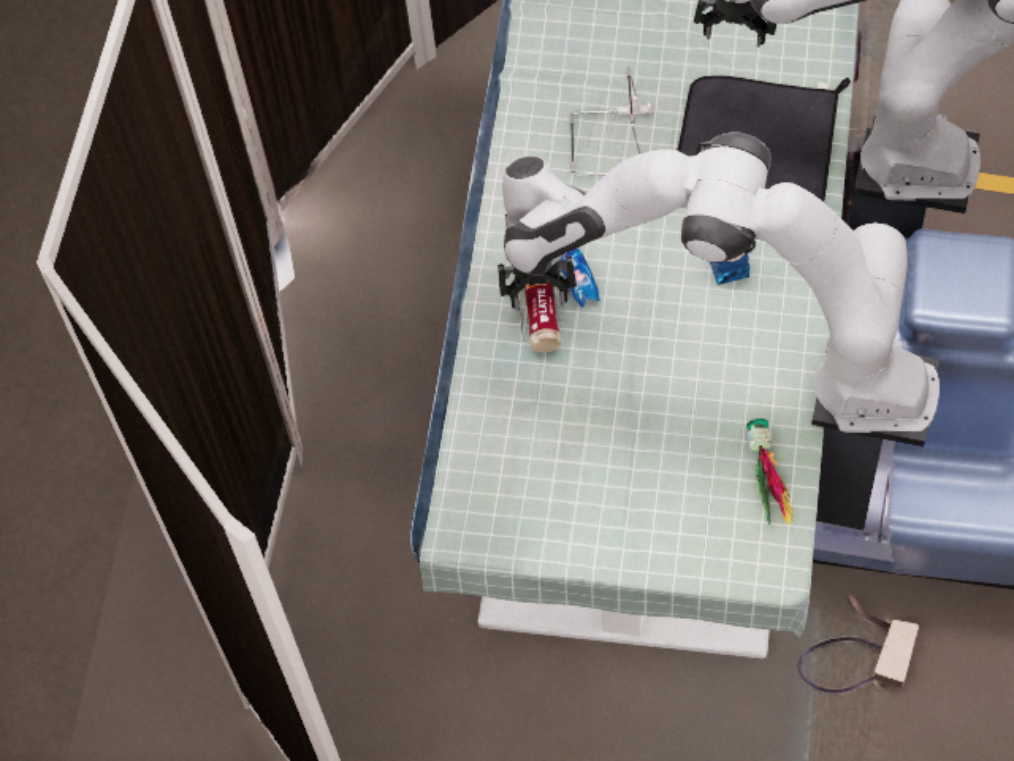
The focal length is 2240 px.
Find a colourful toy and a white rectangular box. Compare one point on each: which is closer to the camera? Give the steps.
Colourful toy: at (761, 428), depth ≈ 399.5 cm
White rectangular box: at (900, 644), depth ≈ 456.6 cm
Comparison: 399.5 < 456.6
Closer: colourful toy
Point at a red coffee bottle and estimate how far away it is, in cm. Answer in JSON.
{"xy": [542, 327], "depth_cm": 409.4}
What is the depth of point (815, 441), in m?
4.020
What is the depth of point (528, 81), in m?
4.418
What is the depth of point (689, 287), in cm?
418.2
